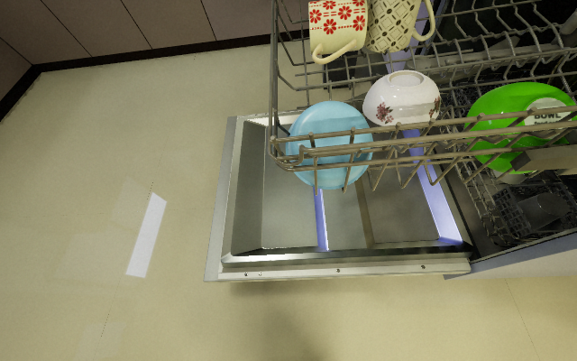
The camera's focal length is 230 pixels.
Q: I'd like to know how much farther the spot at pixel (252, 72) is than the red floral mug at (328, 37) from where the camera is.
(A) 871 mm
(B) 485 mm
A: A
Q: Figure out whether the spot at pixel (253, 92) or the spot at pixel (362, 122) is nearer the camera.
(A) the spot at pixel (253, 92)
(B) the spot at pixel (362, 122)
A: B
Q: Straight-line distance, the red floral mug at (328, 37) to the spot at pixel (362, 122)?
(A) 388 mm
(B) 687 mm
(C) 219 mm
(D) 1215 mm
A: C
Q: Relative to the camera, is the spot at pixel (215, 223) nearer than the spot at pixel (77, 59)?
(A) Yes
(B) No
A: A
